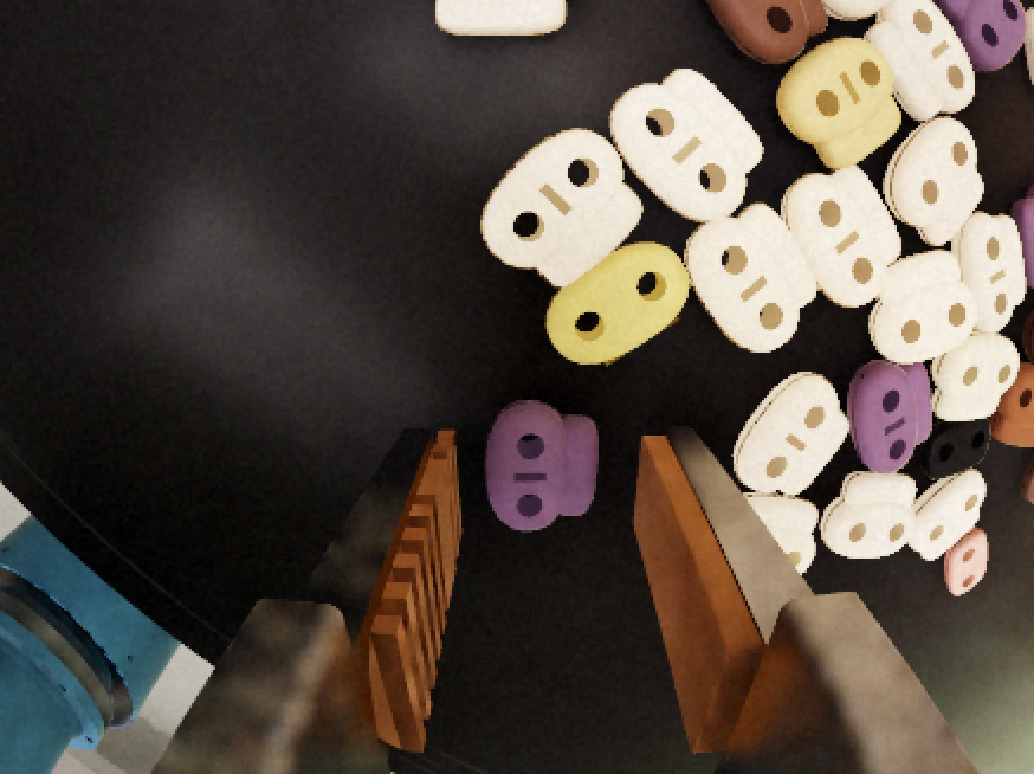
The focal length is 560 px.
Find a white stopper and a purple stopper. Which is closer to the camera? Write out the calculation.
White stopper: pixel (921, 31), depth ≈ 5.0 cm
Purple stopper: pixel (554, 481), depth ≈ 7.8 cm
Compare the depths: 5.0 < 7.8
Closer to the camera: white stopper
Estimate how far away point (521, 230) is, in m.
0.070
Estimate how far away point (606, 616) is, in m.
0.096
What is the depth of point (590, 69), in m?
0.060
